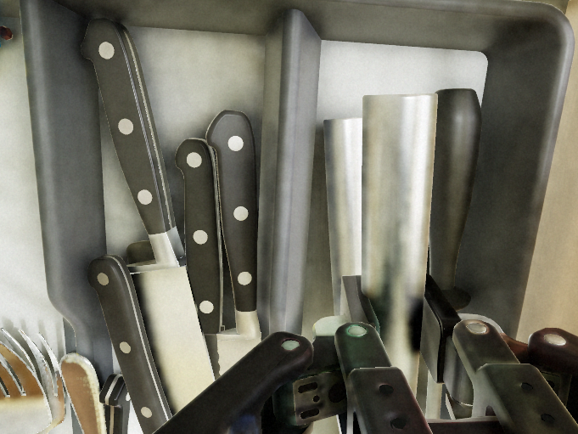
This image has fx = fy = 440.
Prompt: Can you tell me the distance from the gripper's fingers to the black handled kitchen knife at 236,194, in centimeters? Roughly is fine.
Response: 9 centimeters

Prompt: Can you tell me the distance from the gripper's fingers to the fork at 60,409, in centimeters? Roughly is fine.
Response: 21 centimeters

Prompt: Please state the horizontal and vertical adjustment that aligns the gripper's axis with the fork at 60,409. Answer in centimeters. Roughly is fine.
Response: 17 centimeters to the left; 11 centimeters down

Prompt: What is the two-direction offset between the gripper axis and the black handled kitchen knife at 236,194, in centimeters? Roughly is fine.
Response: 6 centimeters to the left; 3 centimeters up

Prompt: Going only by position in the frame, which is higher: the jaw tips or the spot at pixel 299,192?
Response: the spot at pixel 299,192

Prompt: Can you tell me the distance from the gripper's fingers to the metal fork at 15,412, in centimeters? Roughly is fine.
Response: 23 centimeters

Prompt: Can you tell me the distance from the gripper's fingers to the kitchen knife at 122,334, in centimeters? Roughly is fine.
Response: 14 centimeters

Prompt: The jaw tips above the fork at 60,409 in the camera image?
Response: yes

